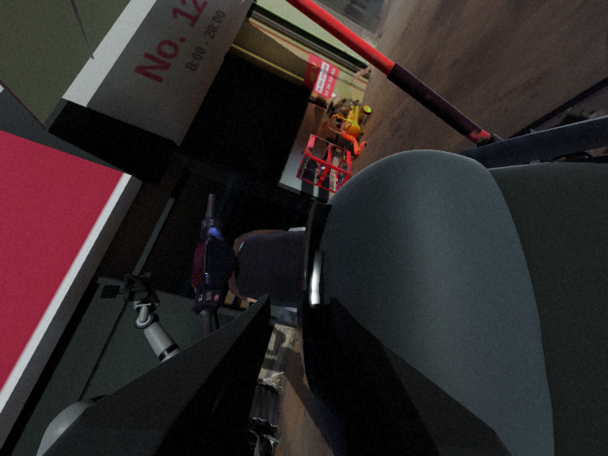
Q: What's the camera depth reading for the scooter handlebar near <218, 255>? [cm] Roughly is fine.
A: 75 centimetres.
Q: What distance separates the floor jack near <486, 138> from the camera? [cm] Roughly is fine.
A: 64 centimetres.
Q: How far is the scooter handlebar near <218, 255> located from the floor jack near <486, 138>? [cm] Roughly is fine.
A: 109 centimetres.
